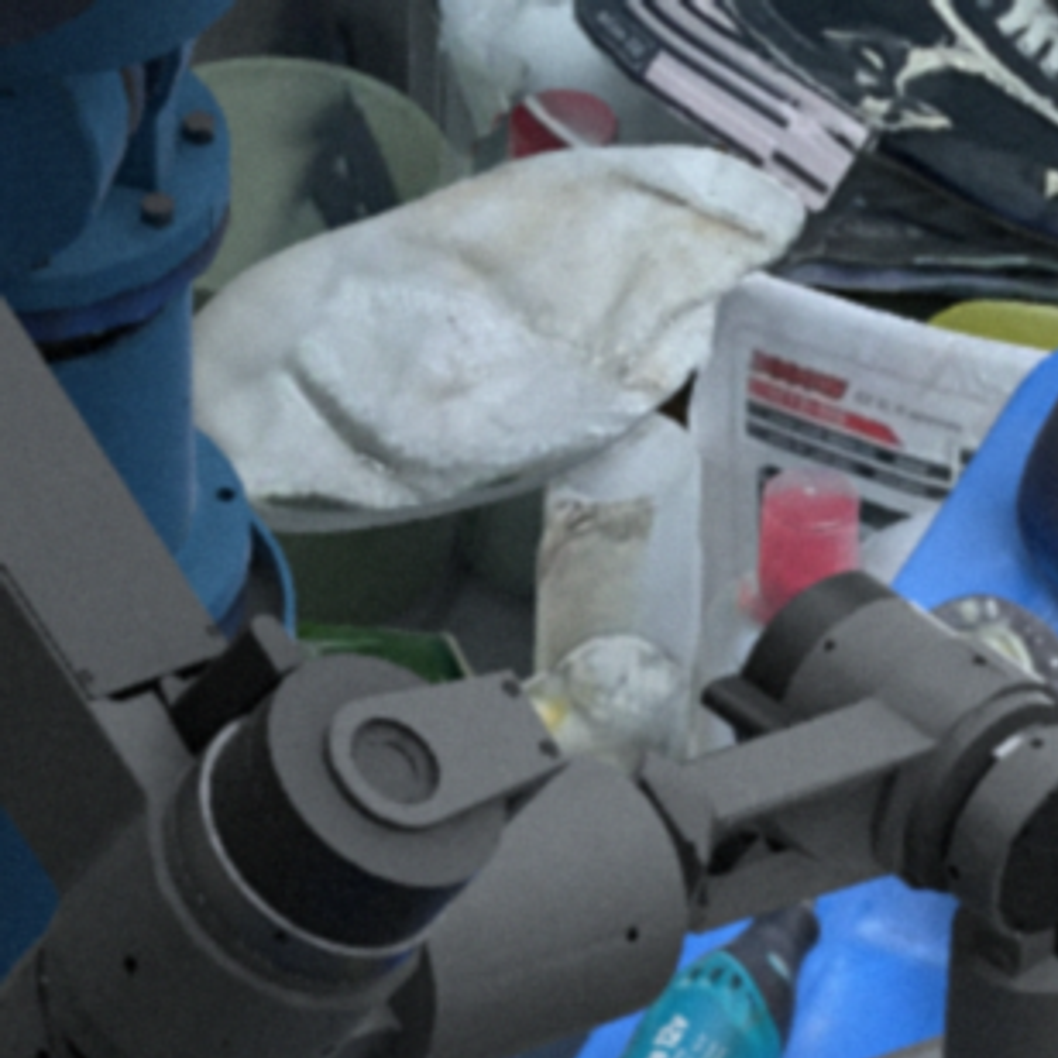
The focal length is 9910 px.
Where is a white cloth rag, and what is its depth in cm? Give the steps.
Position in the image: (331, 369)
Edges: (449, 189), (558, 473)
Apparent span = √((558 − 449)² + (473 − 189)²) = 304 px
Actual span ≈ 11.5 cm
Depth = focal length × actual span ÷ apparent span = 9910 × 11.5 ÷ 304 = 374.9 cm
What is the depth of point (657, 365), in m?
3.727
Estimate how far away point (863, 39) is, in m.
3.757
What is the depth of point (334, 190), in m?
3.936
